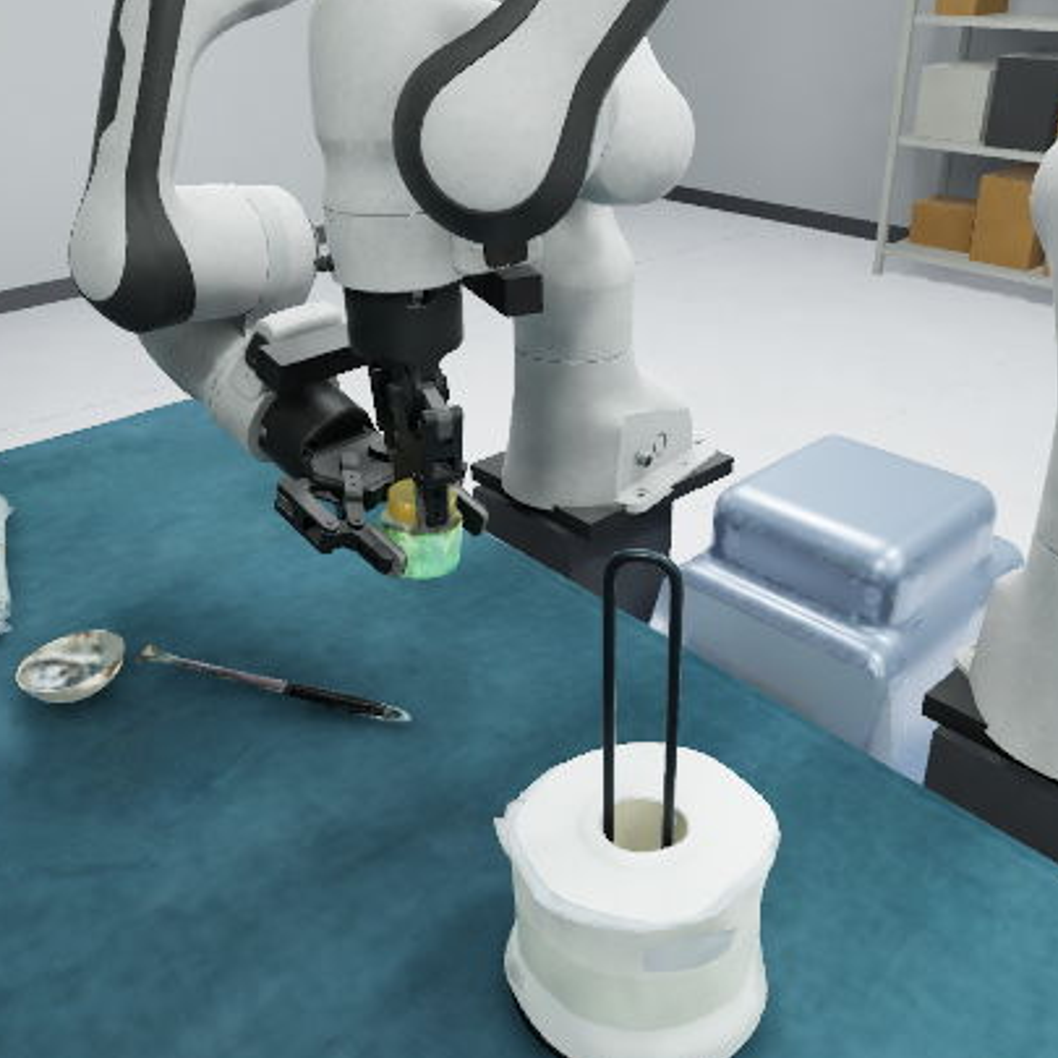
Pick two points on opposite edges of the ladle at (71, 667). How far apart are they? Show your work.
Physical span ≈ 7.4 cm
Edge pixels: (21, 684), (125, 650)
Apparent span = √((125 - 21)² + (684 - 650)²) = 109 px
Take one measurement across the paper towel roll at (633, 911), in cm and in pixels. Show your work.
Physical span ≈ 11.6 cm
Edge pixels: (514, 911), (759, 911)
Apparent span = 759 - 514 = 245 px
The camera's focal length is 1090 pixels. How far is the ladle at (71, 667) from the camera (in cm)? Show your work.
Distance = focal length · physical span / apparent span = 1090 · 7.4 / 109 = 74.0 cm
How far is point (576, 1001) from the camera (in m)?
0.505
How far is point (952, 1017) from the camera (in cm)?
54.3
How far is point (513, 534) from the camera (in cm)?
104.5
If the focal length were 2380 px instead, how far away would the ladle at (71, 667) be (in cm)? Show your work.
Distance = focal length · physical span / apparent span = 2380 · 7.4 / 109 = 161.6 cm
